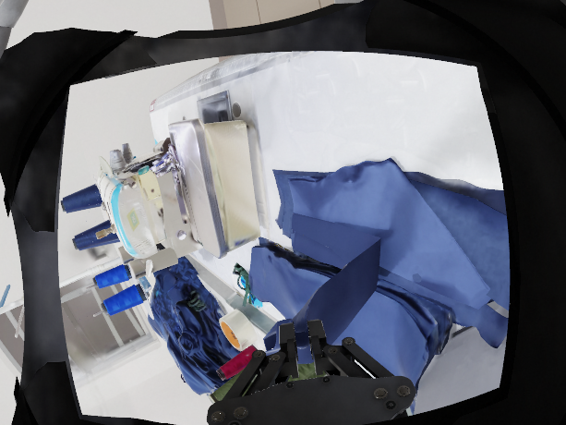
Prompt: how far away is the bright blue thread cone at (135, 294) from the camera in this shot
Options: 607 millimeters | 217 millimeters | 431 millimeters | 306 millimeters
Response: 607 millimeters

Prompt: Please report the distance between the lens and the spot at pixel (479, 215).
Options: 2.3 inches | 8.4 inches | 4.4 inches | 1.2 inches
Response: 8.4 inches

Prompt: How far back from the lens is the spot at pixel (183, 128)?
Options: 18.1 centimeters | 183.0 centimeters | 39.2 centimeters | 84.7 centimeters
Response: 39.2 centimeters

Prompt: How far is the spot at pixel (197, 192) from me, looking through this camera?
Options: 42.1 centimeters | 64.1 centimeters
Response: 42.1 centimeters

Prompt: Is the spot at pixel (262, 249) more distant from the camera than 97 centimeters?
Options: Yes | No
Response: No

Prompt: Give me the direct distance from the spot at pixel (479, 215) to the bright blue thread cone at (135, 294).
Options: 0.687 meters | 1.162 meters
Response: 0.687 meters

